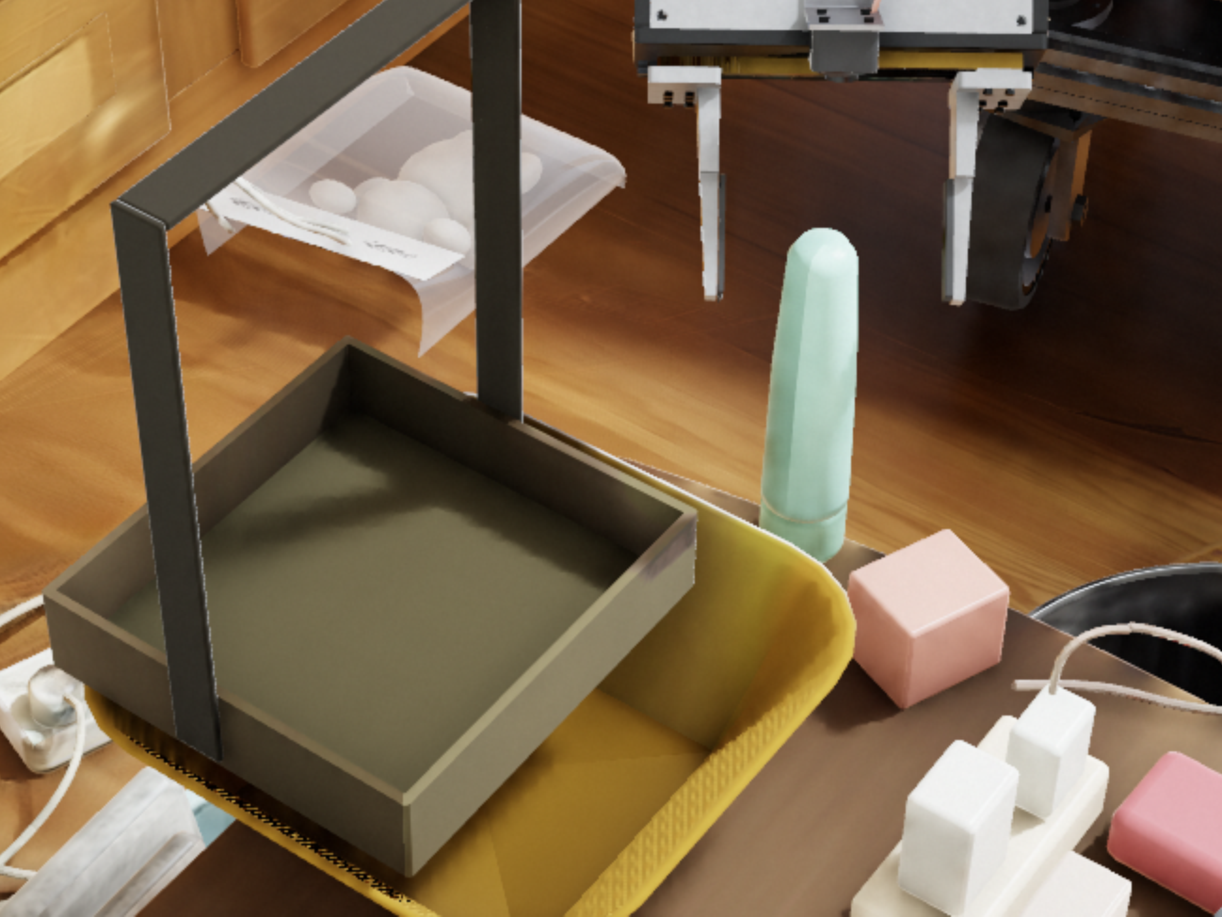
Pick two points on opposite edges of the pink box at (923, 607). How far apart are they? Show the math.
Real size ≈ 5.6 cm
Endpoints: (896, 551), (959, 681)
Size in pixels = √((959 - 896)² + (681 - 551)²) = 144 px
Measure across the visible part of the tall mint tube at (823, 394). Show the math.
Real size ≈ 3.3 cm
Endpoints: (770, 391), (854, 397)
Size in pixels = √((854 - 770)² + (397 - 391)²) = 84 px
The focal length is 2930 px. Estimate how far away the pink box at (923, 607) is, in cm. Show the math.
Distance = focal length · real size / size in pixels = 2930 · 5.6 / 144 = 113.9 cm
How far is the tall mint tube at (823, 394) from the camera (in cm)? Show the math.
Distance = focal length · real size / size in pixels = 2930 · 3.3 / 84 = 115.1 cm
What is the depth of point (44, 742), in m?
1.70
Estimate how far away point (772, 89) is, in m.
2.21
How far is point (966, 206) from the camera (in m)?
1.09
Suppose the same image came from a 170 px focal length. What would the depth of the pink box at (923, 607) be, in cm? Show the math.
Distance = focal length · real size / size in pixels = 170 · 5.6 / 144 = 6.6 cm
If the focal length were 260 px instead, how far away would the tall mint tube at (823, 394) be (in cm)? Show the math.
Distance = focal length · real size / size in pixels = 260 · 3.3 / 84 = 10.2 cm
